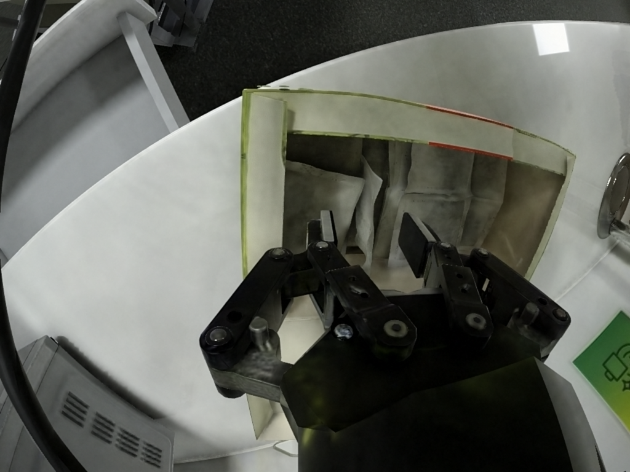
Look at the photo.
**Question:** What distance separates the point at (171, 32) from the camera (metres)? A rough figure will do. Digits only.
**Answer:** 0.73

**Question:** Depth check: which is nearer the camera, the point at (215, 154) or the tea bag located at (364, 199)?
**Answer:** tea bag located at (364, 199)

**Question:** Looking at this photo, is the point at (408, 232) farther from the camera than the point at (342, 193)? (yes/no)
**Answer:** No

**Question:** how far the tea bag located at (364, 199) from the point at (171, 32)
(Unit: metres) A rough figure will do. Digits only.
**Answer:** 1.01

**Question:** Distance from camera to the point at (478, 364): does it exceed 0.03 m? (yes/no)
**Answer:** Yes

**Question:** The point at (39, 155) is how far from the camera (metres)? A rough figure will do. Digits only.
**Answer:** 0.32

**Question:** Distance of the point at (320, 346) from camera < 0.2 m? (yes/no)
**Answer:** Yes

